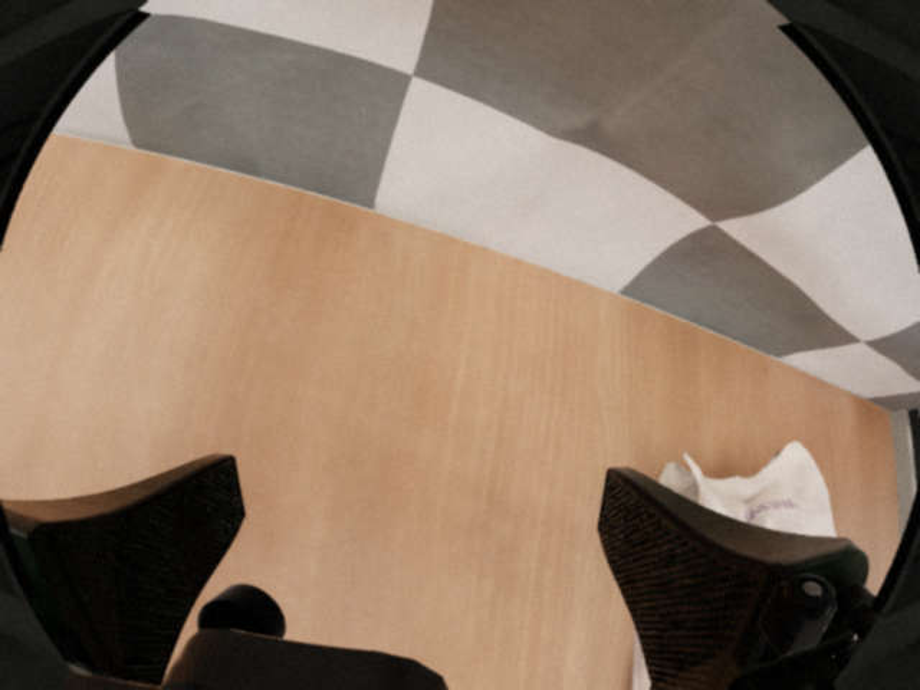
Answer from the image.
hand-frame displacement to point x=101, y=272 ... left 17 centimetres, up 6 centimetres, forward 8 centimetres
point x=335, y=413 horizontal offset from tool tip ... left 4 centimetres
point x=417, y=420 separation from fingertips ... 9 centimetres
